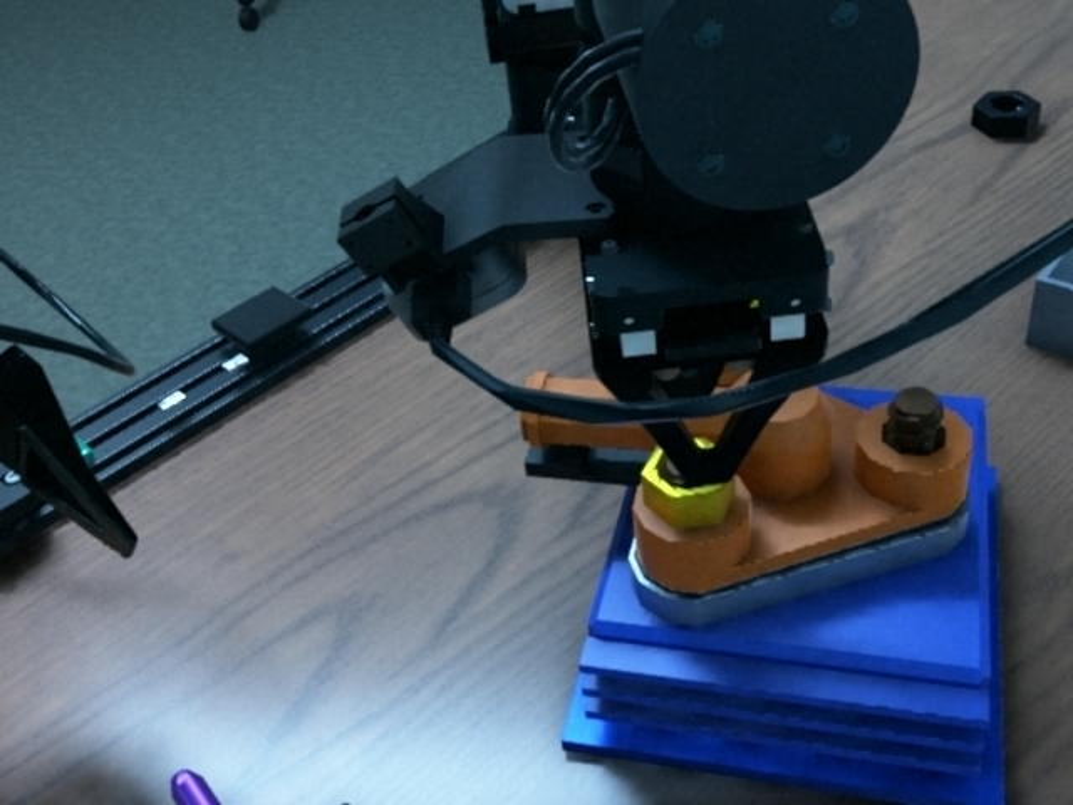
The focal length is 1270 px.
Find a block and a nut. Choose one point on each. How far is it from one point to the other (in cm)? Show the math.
Block: pixel (886, 618), depth: about 46.8 cm
Nut: pixel (669, 505), depth: about 44.7 cm
Gap in the image plane: about 9.3 cm
Depth gap = 46.8 - 44.7 = 2.1 cm
Total distance = sqrt(gap in the image plane^2 + depth gap^2) = sqrt(9.3^2 + 2.1^2) = 9.5 cm
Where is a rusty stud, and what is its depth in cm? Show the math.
Position in the image: (926, 413)
Edge pixels: (911, 455), (918, 385)
Span in pixels = sqrt((918 - 911)^2 + (455 - 385)^2) = 70 px
True span: about 2.6 cm
Distance = focal length * true span / span in pixels = 1270 * 2.6 / 70 = 47.2 cm
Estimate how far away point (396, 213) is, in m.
0.346
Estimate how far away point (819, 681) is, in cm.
45.8
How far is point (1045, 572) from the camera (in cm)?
55.2
